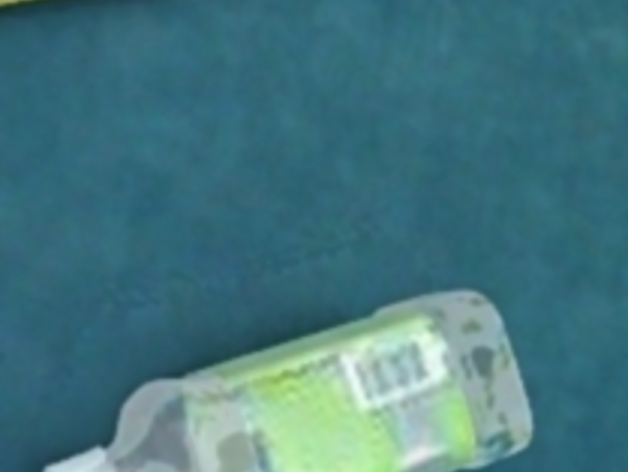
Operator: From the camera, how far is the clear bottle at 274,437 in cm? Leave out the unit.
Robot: 33.0
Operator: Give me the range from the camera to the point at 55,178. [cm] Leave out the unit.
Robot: 36.3
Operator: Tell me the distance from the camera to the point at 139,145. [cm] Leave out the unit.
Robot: 37.9
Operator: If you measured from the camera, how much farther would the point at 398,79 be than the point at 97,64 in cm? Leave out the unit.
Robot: 5.7
